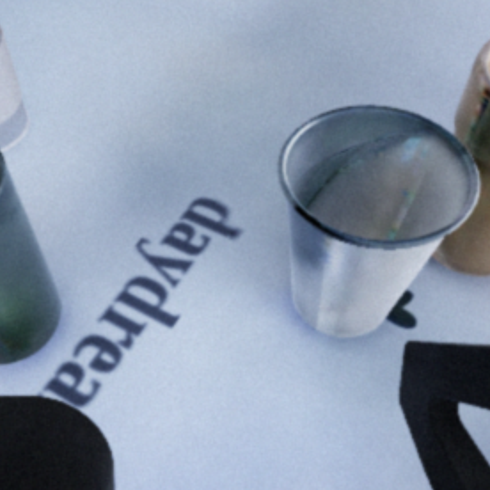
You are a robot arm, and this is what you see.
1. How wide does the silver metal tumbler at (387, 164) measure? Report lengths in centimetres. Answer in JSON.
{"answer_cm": 7.9}
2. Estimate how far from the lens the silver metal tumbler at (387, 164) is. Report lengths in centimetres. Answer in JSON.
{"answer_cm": 28.0}
